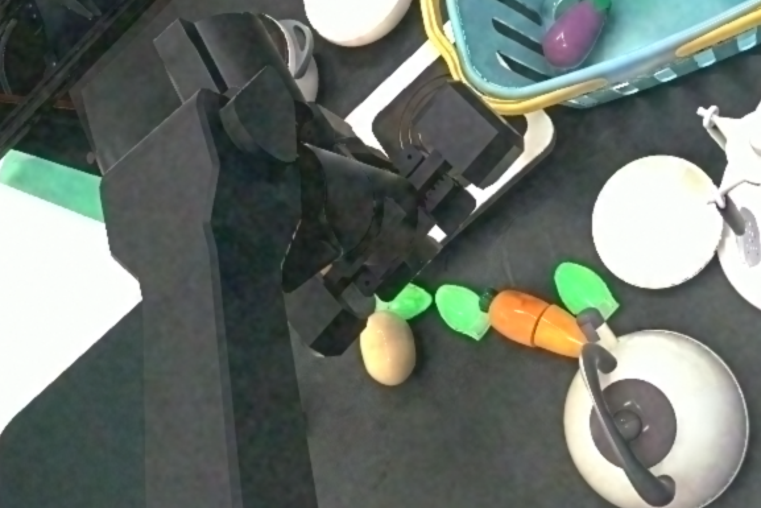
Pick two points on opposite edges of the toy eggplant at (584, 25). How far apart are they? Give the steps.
True size: about 6.8 cm
Edge pixels: (548, 62), (610, 0)
Size in the image = sqrt((610 - 548)^2 + (62 - 0)^2) = 88 px
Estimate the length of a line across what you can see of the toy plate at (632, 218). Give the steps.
True size: about 9.8 cm
Edge pixels: (639, 158), (672, 283)
Size in the image = sqrt((672 - 639)^2 + (283 - 158)^2) = 129 px
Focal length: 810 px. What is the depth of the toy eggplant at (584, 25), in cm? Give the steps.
Distance from the camera = focal length * true size / size in the image = 810 * 6.8 / 88 = 62.6 cm
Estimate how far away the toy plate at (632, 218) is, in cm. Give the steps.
Distance from the camera = focal length * true size / size in the image = 810 * 9.8 / 129 = 61.5 cm
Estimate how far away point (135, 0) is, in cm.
89.6
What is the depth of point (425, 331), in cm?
67.5
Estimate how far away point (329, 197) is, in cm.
38.4
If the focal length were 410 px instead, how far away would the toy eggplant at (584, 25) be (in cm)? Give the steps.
Distance from the camera = focal length * true size / size in the image = 410 * 6.8 / 88 = 31.7 cm
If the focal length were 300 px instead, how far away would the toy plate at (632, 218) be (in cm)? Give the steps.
Distance from the camera = focal length * true size / size in the image = 300 * 9.8 / 129 = 22.8 cm
